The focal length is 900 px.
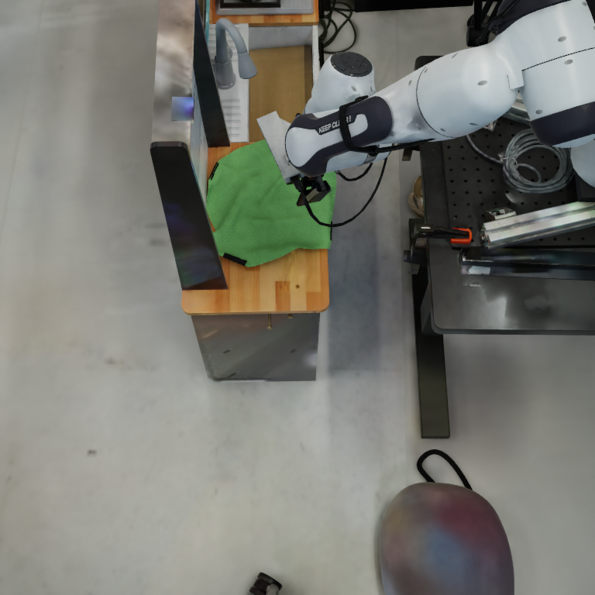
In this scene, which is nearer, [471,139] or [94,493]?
[471,139]

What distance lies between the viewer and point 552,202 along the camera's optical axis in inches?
66.12

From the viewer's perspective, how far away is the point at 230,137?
1934 millimetres

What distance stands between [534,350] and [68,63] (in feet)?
5.257

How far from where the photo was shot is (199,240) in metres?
1.596

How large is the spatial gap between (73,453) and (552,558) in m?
1.185

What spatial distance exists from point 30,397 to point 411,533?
1014mm

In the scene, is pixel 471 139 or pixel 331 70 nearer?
pixel 331 70

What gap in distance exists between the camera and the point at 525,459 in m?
2.228

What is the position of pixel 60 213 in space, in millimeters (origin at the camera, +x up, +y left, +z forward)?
(235, 663, 2509)

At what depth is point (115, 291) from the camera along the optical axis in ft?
7.913

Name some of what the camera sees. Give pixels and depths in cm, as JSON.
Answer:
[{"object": "grey faucet", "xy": [246, 68], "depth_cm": 182.1}]

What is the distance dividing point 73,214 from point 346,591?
4.086 feet

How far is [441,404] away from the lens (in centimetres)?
225.0

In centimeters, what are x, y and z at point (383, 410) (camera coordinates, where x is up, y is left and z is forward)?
(-28.7, -21.7, 227.7)

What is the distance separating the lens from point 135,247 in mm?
2466

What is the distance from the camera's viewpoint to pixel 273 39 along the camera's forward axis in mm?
2111

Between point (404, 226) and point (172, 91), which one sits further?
point (404, 226)
